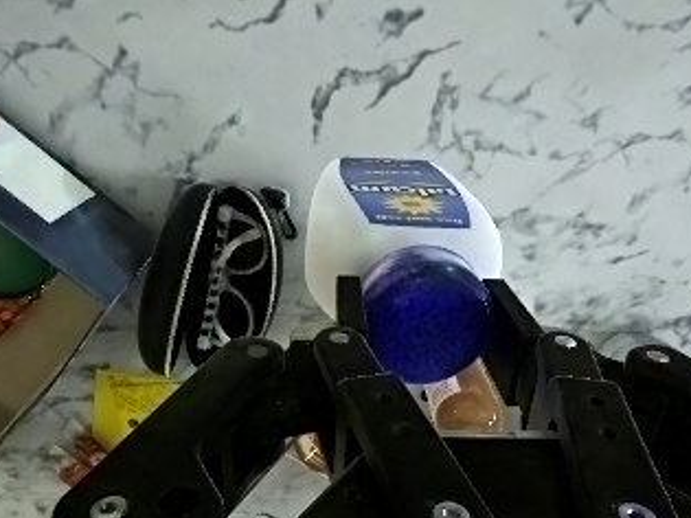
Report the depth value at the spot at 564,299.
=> 47.1 cm
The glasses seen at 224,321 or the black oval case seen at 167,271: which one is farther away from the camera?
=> the glasses
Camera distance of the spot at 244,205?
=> 42.7 cm
